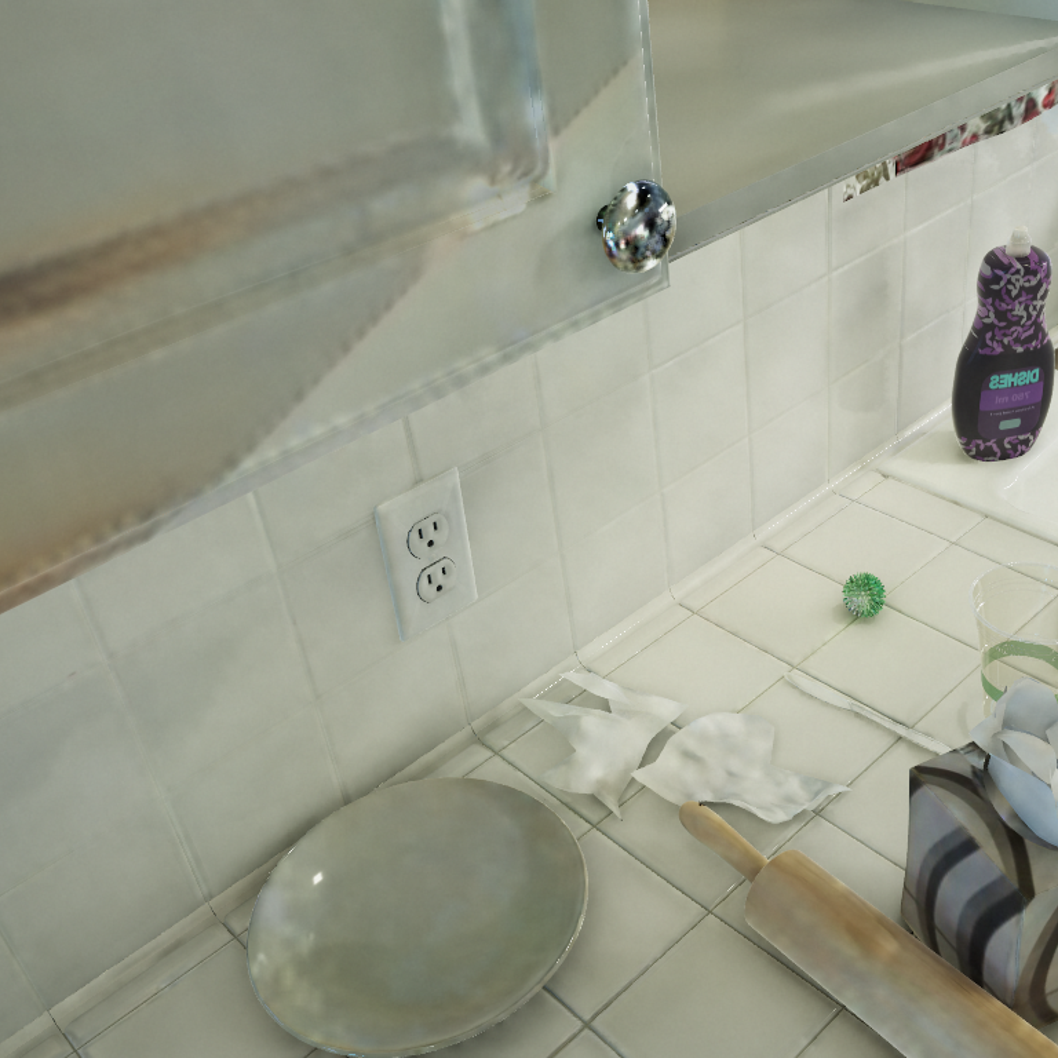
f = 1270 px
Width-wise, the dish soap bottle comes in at 3.4 inches.
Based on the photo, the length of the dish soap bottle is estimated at 9.2 inches.
